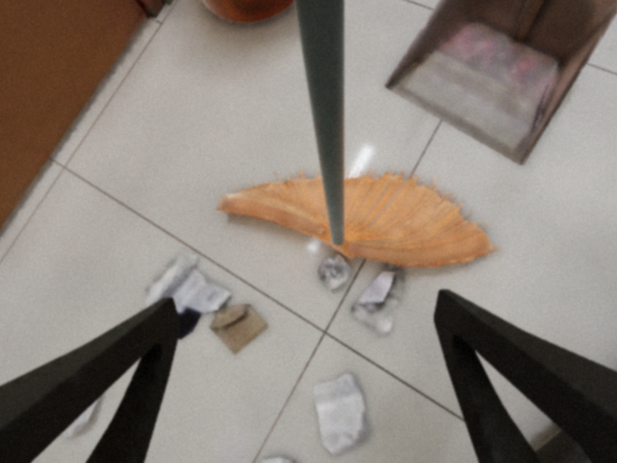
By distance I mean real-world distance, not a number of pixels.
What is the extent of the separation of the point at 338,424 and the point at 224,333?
224 mm

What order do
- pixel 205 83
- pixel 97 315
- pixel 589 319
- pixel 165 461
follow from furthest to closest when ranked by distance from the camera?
pixel 205 83
pixel 97 315
pixel 165 461
pixel 589 319

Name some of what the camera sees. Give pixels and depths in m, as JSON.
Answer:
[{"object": "brown cardboard scrap", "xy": [243, 323], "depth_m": 0.555}, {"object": "dustpan", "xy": [542, 39], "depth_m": 0.534}, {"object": "crumpled paper", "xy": [377, 296], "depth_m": 0.513}, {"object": "white paper scrap", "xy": [349, 421], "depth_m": 0.508}, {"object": "orange broom", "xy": [424, 232], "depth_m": 0.520}]

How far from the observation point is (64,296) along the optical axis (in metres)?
0.61

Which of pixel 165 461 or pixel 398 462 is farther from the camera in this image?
pixel 165 461

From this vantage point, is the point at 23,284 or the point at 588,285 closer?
the point at 588,285

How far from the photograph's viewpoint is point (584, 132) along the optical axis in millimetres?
524

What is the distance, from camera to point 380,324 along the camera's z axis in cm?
52.2

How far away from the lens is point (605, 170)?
1.679 feet

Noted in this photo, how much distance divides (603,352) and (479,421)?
1.797ft

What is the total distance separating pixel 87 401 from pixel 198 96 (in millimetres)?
663

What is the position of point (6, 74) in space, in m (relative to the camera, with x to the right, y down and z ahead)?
(-0.486, -0.254, 0.521)

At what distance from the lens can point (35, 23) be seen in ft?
1.70

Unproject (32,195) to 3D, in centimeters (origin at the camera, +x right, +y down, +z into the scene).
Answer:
(-55.0, -7.3, 65.6)

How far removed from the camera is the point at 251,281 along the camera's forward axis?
56.5cm

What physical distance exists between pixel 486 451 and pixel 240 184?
553 mm

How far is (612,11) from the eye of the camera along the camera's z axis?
41.9 centimetres

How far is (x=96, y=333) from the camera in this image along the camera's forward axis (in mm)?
591
